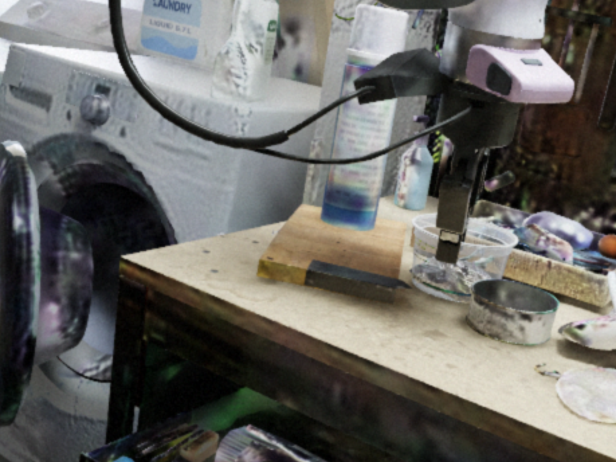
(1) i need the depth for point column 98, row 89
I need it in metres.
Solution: 1.68 m.
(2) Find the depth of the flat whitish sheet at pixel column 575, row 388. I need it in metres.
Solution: 0.66 m.
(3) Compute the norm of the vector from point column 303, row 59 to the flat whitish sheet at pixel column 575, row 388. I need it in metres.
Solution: 1.70 m.
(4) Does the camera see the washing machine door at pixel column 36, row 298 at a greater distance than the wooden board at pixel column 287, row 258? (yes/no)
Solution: Yes.
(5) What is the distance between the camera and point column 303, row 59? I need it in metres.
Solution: 2.24 m.
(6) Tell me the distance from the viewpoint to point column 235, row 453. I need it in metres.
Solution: 0.80 m.
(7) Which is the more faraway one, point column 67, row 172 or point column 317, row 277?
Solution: Point column 67, row 172.
